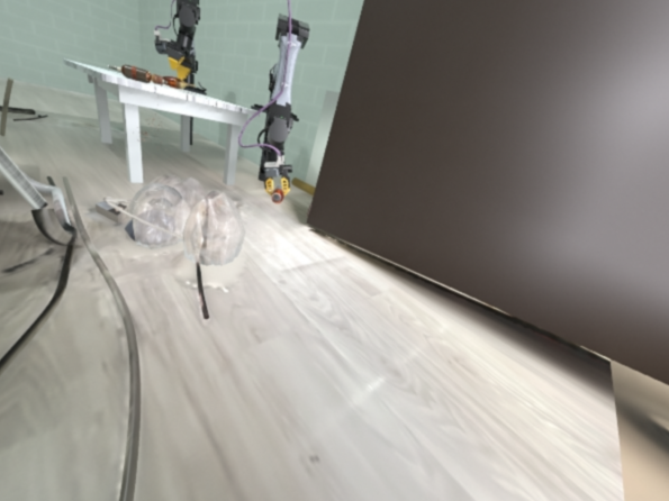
The clear plastic bag at 152,215 lies at roughly 0.508 metres from the camera.
The distance from the camera to the surface at 400,6 is 0.604 metres.
Out of the surface at 467,49 and the surface at 454,280, closest to the camera is the surface at 467,49.
The surface at 454,280 and the clear plastic bag at 152,215 are 0.800 metres apart.
The distance from the camera to the surface at 440,256 comes out to 0.762 metres.
Along the camera's viewing axis, the surface at 529,284 is 0.716 metres out.
